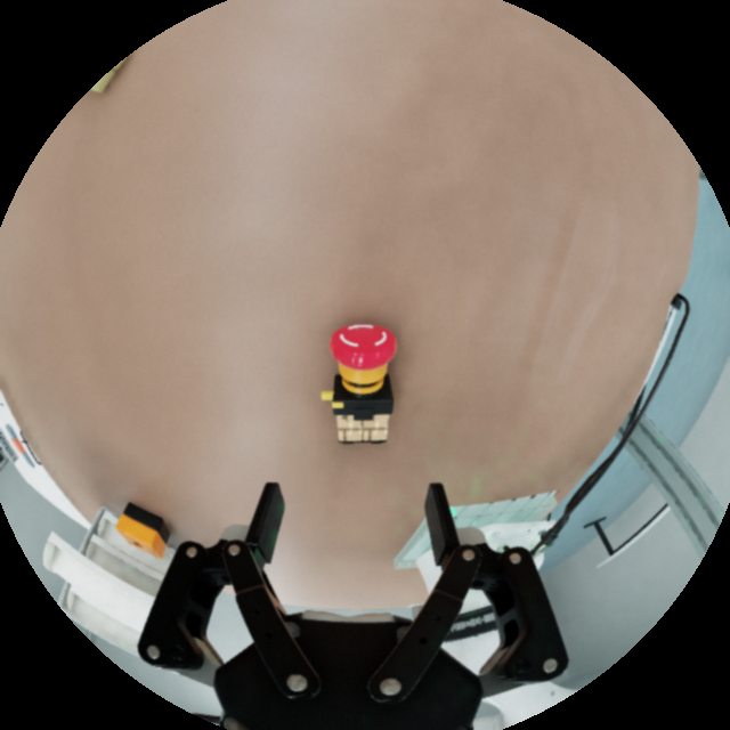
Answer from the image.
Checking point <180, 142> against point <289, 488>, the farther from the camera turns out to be point <289, 488>.
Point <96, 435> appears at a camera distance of 9 inches.
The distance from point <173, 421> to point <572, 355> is 15 inches.
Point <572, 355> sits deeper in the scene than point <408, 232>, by 2 inches.
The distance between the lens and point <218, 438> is 9 inches.
